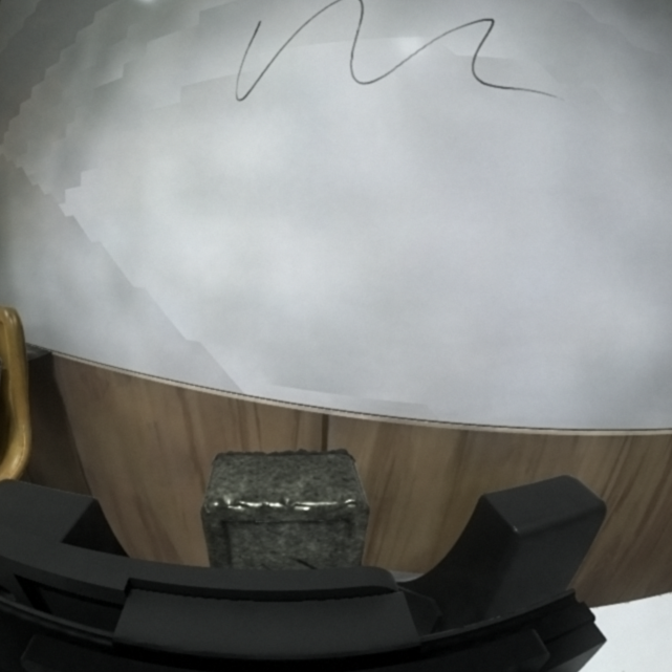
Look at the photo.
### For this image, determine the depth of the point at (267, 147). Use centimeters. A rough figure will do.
Approximately 42 cm.

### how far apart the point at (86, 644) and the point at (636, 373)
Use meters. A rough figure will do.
Approximately 0.55 m.

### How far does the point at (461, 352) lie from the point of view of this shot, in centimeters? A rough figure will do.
Approximately 44 cm.

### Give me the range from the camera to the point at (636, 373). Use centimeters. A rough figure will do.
Approximately 39 cm.

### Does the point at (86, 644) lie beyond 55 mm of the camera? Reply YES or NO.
NO.

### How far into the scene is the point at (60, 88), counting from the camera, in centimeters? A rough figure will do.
Approximately 46 cm.

